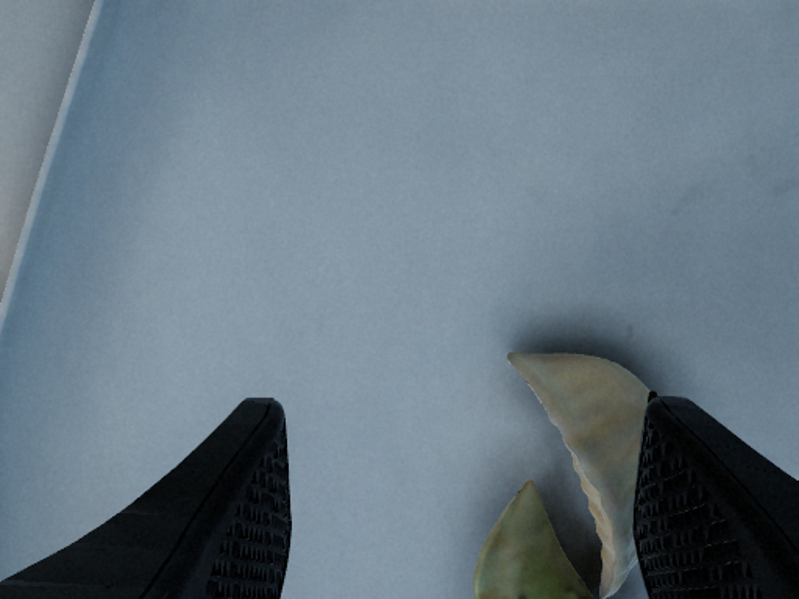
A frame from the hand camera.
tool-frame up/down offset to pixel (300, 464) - down by 0.04 metres
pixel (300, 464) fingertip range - 0.07 metres
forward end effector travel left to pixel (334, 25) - 0.08 metres
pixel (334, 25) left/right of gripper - left
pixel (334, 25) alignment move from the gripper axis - left by 0.02 metres / up by 0.05 metres
